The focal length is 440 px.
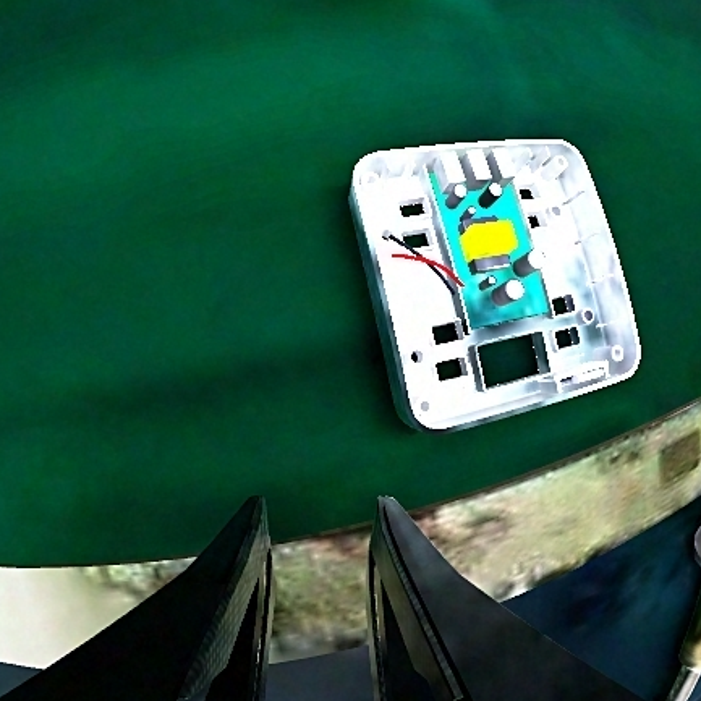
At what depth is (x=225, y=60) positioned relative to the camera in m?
0.16

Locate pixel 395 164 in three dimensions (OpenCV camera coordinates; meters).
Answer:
(0.017, -0.068, 0.148)

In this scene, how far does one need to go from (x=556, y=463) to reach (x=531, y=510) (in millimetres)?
21

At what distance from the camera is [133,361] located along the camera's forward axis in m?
0.15

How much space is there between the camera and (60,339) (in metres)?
0.15

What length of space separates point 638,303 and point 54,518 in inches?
10.65

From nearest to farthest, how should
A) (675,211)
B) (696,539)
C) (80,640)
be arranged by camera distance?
1. (80,640)
2. (696,539)
3. (675,211)

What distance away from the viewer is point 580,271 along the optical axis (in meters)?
0.16

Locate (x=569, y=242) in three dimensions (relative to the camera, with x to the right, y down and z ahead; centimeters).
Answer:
(9.3, -4.5, 16.4)

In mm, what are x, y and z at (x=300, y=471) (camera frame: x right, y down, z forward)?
(-18, 44, 151)

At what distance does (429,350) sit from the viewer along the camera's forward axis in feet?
0.51

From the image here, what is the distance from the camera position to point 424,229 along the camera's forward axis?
15.6 cm

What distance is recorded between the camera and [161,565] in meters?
0.14

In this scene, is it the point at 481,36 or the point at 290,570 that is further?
the point at 481,36

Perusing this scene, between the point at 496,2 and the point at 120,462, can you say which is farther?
the point at 496,2

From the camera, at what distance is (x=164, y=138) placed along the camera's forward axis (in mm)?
157

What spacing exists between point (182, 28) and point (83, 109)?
0.06 metres

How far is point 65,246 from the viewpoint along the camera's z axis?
150 mm

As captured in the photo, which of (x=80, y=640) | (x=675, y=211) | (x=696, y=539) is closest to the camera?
(x=80, y=640)

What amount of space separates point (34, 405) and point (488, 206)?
0.20 m

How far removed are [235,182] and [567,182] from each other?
13.9cm

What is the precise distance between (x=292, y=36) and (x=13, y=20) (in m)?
0.19
